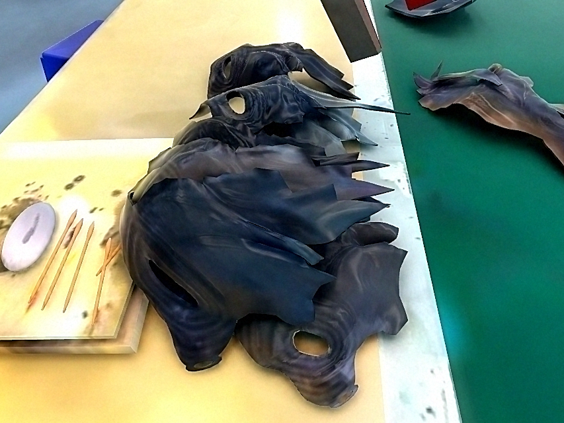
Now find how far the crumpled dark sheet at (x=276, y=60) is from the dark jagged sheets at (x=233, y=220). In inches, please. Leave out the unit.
8.8

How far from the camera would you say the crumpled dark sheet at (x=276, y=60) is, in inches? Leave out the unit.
14.4

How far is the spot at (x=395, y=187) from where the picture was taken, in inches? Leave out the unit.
11.4

